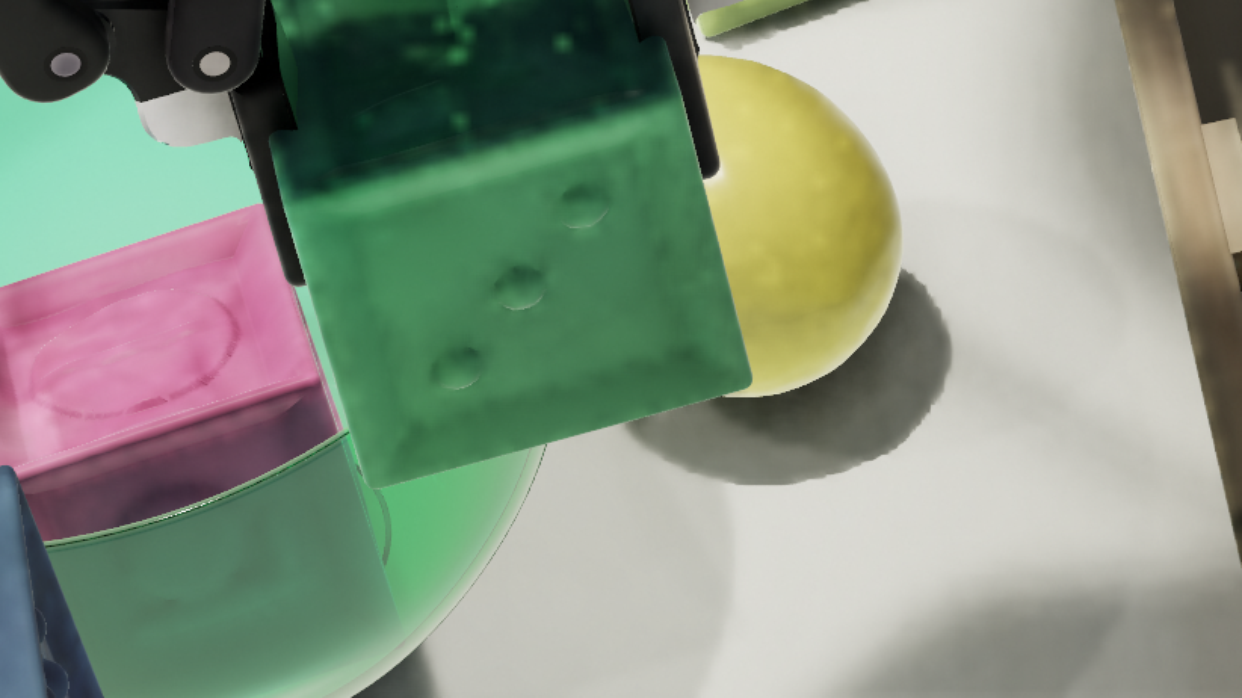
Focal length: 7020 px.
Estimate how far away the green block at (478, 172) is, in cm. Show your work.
True size: about 5.3 cm
Endpoints: (288, 225), (687, 115)
Apparent size = sqrt((687 - 288)^2 + (225 - 115)^2) = 414 px
Depth = focal length * true size / apparent size = 7020 * 5.3 / 414 = 89.9 cm
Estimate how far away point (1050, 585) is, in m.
1.080
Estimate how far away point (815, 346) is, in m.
1.100
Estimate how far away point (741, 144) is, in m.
1.097
